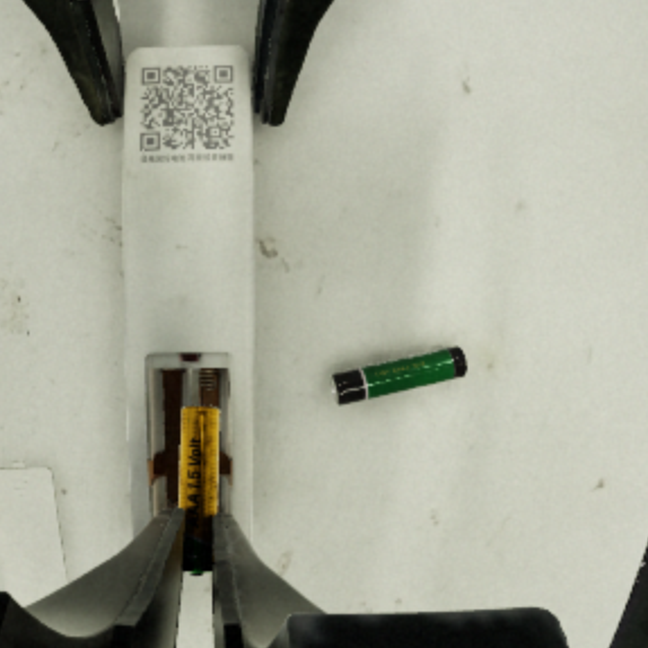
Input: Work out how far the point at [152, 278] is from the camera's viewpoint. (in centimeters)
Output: about 15.1 centimeters
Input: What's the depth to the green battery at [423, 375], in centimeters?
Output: about 17.8 centimeters
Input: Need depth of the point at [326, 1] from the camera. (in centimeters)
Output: about 11.9 centimeters
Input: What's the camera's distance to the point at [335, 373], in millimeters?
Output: about 177 millimeters
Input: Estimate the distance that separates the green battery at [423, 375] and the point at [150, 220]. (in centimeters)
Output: about 9.2 centimeters
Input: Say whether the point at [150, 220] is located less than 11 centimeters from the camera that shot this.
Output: no
